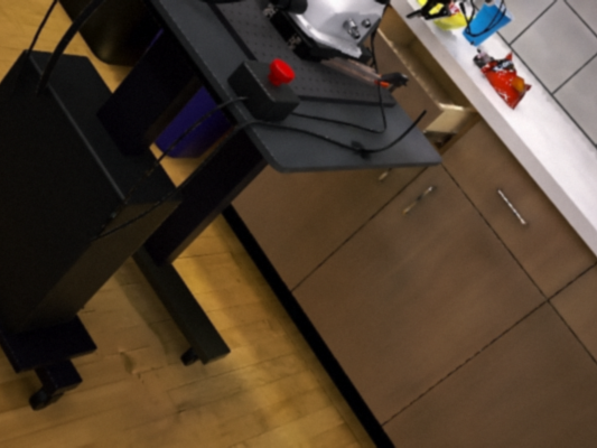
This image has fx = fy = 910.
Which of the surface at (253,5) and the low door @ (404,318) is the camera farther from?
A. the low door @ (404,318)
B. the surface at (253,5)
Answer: A. the low door @ (404,318)
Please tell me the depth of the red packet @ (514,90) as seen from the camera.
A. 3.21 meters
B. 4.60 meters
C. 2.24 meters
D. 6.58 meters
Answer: C. 2.24 meters
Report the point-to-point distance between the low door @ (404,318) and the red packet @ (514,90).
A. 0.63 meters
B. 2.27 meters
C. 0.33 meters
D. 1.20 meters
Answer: A. 0.63 meters
